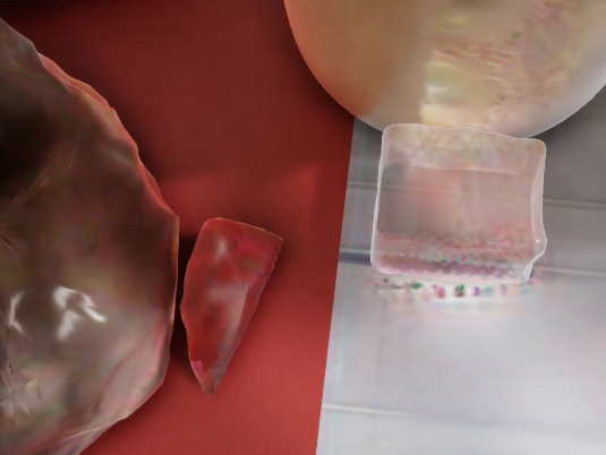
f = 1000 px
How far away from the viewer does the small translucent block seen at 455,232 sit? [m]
0.20 m

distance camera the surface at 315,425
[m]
0.20 m

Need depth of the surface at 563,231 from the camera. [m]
0.22 m

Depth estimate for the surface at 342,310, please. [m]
0.21 m

